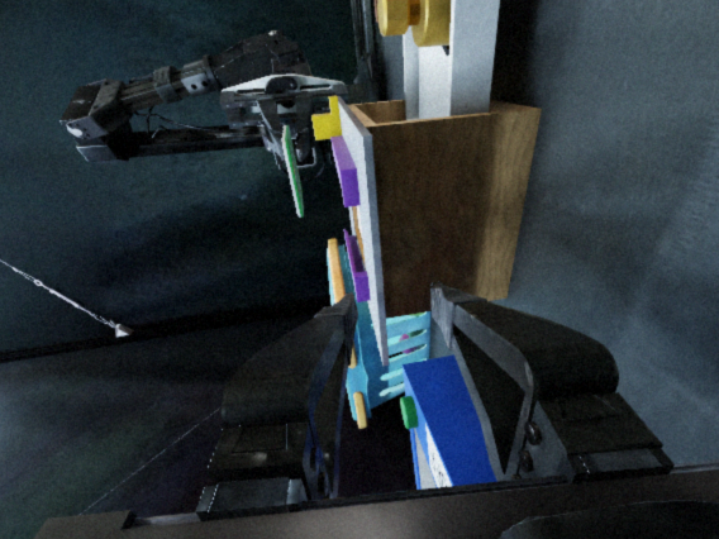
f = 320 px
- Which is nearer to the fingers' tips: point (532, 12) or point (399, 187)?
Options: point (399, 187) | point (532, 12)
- point (399, 187)
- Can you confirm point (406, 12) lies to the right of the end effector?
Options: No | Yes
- Yes
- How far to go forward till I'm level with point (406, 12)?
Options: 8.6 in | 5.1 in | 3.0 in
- 3.0 in
